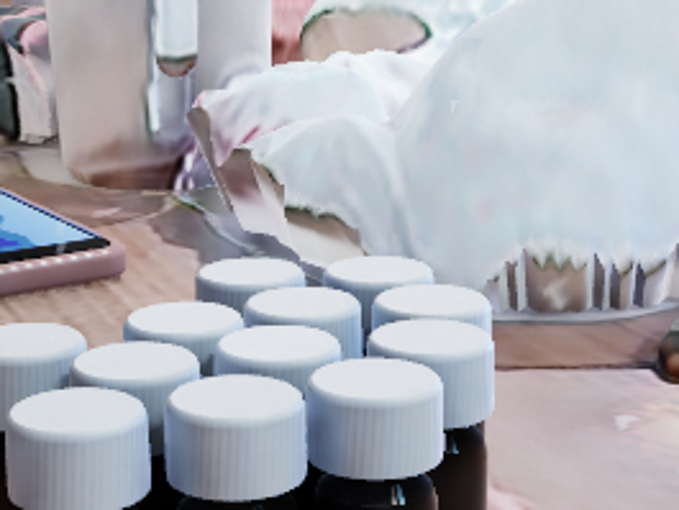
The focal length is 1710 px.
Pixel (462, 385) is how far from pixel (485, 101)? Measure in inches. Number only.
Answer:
7.6
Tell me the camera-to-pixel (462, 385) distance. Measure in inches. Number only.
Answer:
13.9
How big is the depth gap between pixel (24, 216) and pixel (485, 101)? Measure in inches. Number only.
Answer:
4.7
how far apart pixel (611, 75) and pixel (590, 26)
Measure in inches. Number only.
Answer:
0.7
